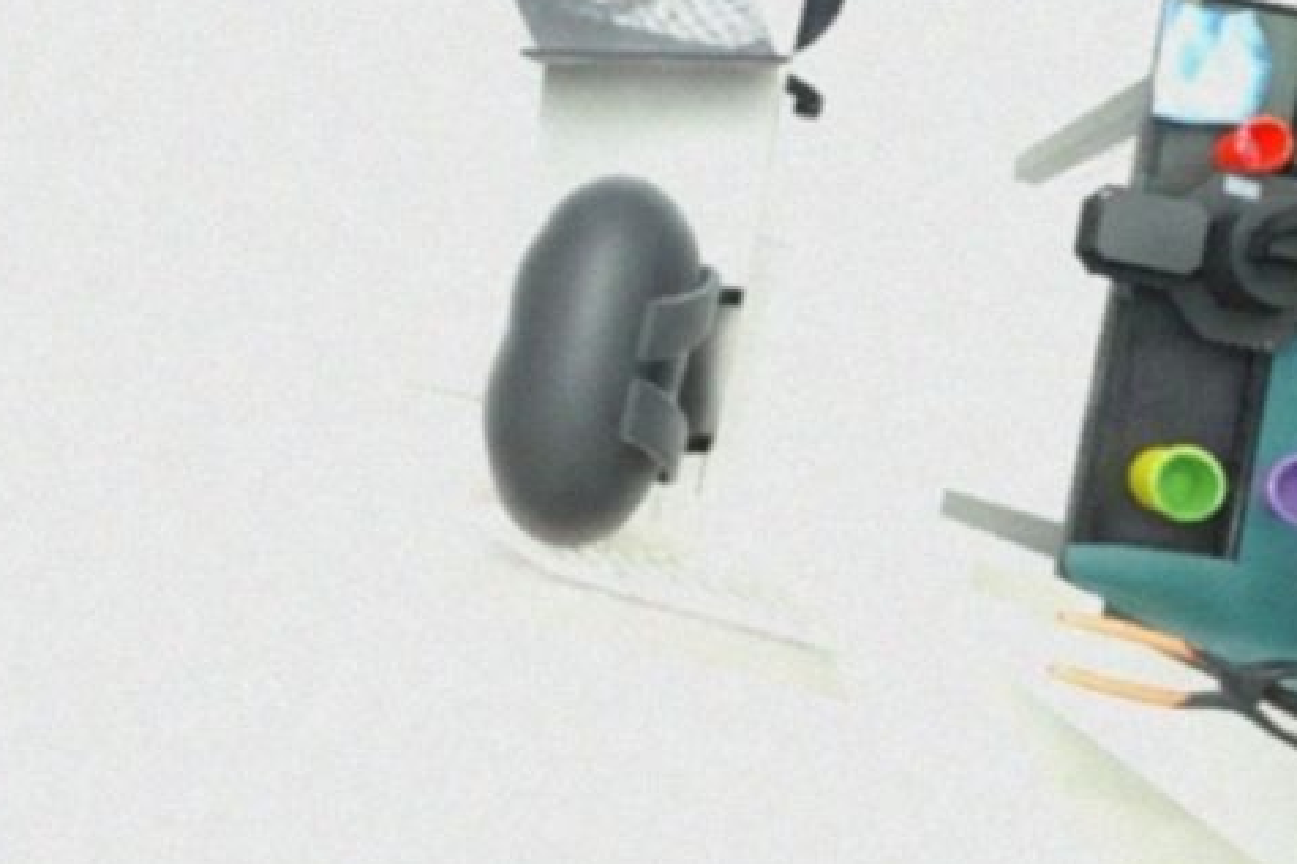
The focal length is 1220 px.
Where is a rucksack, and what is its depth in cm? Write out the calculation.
Position in the image: (606, 252)
Edge pixels: (569, 547), (649, 180)
Apparent size = √((649 − 569)² + (547 − 180)²) = 376 px
Real size ≈ 38.5 cm
Depth = focal length × real size ÷ apparent size = 1220 × 38.5 ÷ 376 = 124.9 cm
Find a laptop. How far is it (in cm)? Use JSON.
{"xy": [600, 12], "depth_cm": 153.2}
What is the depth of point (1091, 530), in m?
1.440
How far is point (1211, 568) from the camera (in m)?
1.399
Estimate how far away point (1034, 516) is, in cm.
168.1
